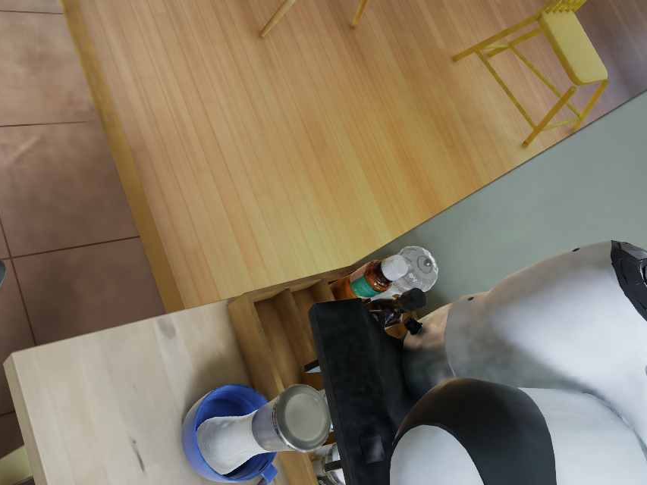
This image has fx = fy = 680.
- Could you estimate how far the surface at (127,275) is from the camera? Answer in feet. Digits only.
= 5.9
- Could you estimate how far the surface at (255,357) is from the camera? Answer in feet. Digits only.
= 2.7
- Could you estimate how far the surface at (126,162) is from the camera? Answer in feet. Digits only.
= 6.3
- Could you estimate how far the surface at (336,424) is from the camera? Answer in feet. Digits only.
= 1.5
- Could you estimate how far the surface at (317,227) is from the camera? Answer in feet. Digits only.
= 7.3
